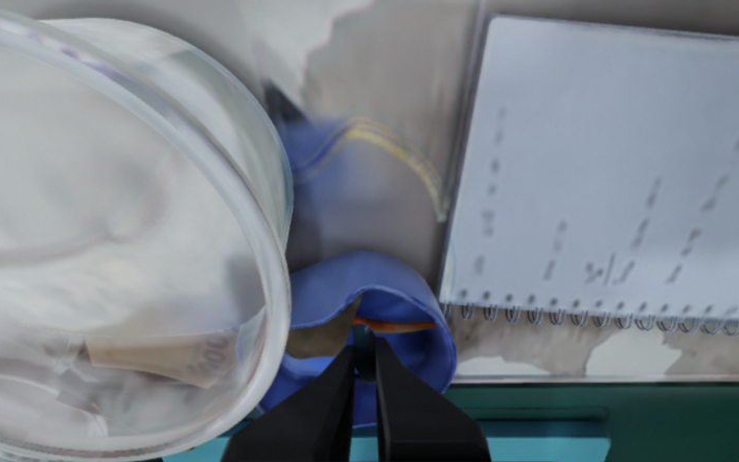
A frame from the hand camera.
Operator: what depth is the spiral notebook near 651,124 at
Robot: 140 mm from the camera.
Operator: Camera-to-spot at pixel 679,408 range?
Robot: 213 mm or so.
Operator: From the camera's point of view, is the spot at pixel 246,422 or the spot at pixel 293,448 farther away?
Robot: The farther one is the spot at pixel 246,422.
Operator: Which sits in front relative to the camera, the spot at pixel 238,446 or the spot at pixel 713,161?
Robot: The spot at pixel 238,446, it seems.
